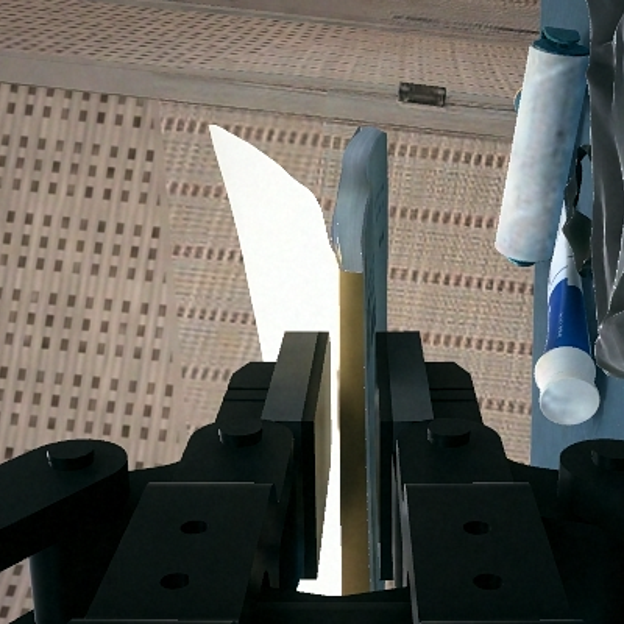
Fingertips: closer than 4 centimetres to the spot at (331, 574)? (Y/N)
N

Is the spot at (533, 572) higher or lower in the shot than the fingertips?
lower

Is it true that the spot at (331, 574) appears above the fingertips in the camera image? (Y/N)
N

